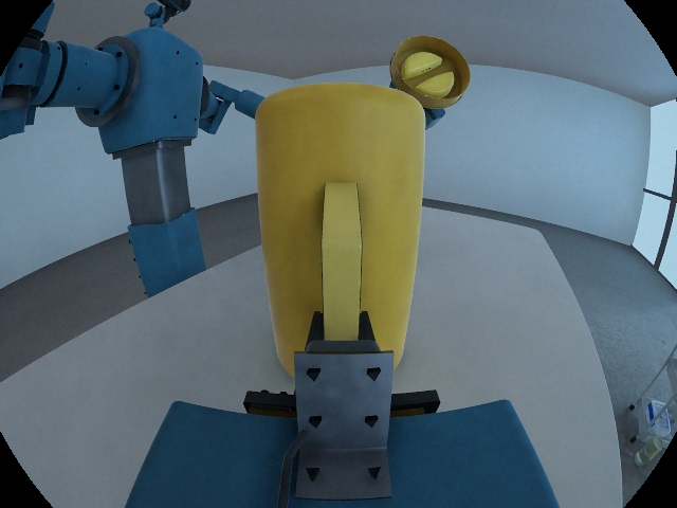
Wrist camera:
As seen in the photo, which lies farther from the camera: the spot at pixel (329, 91) or the yellow jug lid seen at (410, 54)? Reply in plain English.
Answer: The more distant is the yellow jug lid seen at (410, 54).
What's the camera's distance to the spot at pixel (535, 345) (centimetres)? Reply in plain English.
Answer: About 27.4 centimetres from the camera.
Which one is more in the foreground, the spot at pixel (132, 111) or the spot at pixel (167, 124)? Reply in plain English.
Answer: It looks like the spot at pixel (132, 111) is nearer.
How long would a straight line from the spot at pixel (132, 111) to the yellow jug lid seen at (410, 54) be (centimetres)? Reply in plain English.
Answer: roughly 53.7 centimetres
depth of the spot at pixel (190, 109) relative to the spot at pixel (553, 382), how much more
In centimetres, please. Reply in plain English.
Answer: Around 26.2 centimetres, I think.
